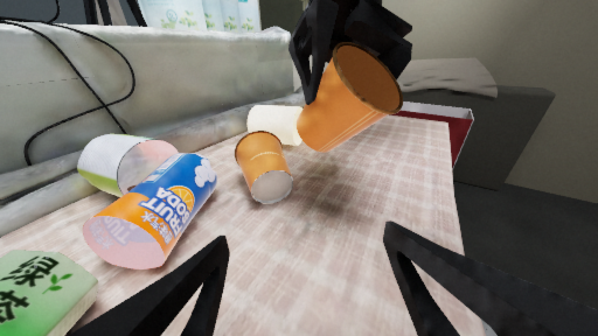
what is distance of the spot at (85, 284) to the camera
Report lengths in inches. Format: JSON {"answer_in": 5.7}
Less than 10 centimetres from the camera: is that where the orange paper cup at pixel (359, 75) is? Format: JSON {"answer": false}
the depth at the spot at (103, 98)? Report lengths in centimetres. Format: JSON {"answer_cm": 29.4}
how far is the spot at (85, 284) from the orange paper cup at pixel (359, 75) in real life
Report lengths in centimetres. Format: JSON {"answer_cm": 28.0}
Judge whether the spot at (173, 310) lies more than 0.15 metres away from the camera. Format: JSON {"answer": false}
